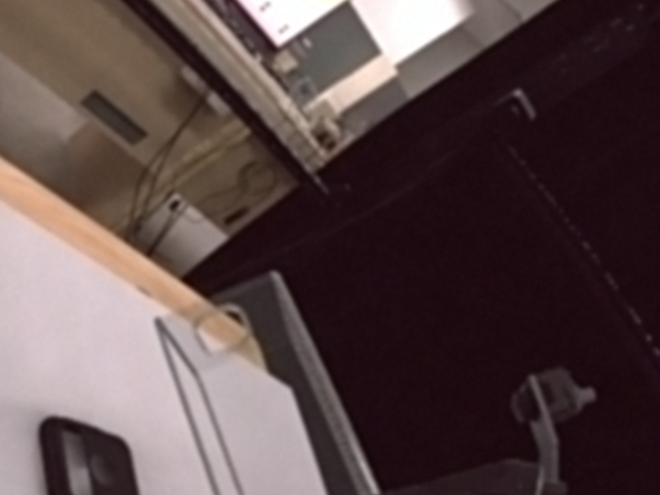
- Find the real distance, not the image one, between the surface at (241, 253) and the surface at (623, 16). Give it in centimeters. Leave out the unit.
= 126
- Would you say the surface at (93, 67) lies more than 79 cm from where the camera is? Return a boolean.
= true
- Depth to the surface at (455, 257), please. Give it in centimeters. Leave out the unit.
= 164
